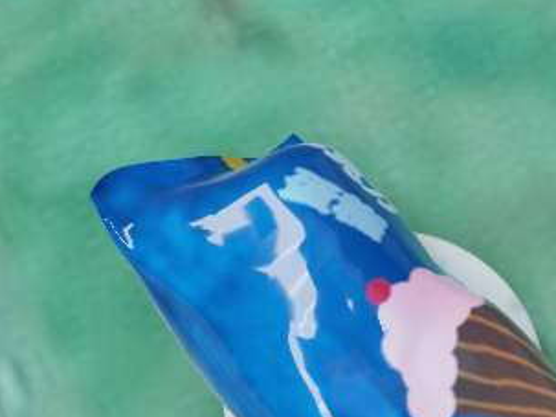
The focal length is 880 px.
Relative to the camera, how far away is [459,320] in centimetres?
14.6

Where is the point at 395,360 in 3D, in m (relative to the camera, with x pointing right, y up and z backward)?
(0.019, -0.025, -0.144)

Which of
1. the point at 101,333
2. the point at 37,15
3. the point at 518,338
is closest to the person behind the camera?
the point at 518,338

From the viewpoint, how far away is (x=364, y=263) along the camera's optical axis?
0.149 metres

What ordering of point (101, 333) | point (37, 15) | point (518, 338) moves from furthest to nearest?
point (37, 15)
point (101, 333)
point (518, 338)

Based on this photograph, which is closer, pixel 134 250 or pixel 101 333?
pixel 134 250

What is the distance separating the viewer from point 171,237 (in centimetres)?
15.8

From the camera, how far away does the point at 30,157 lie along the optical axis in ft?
0.745

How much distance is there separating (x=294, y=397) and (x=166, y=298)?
3.0 cm

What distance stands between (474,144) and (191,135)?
2.72 inches

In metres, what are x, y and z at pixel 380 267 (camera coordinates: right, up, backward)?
(0.018, -0.010, -0.149)

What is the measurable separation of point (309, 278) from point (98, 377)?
74 millimetres

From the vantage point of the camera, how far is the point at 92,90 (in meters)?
0.231

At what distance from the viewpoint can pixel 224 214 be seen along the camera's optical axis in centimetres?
15.7

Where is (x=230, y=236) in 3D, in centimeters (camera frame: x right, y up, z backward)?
(-0.8, -0.5, -15.6)

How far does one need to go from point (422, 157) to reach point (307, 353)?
7.7 centimetres

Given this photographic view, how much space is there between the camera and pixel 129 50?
234mm

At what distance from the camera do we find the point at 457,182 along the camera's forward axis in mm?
203

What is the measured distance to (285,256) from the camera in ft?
0.497

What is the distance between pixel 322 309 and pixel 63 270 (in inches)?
3.43

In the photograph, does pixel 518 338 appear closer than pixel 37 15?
Yes

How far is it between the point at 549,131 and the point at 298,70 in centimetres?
6.4
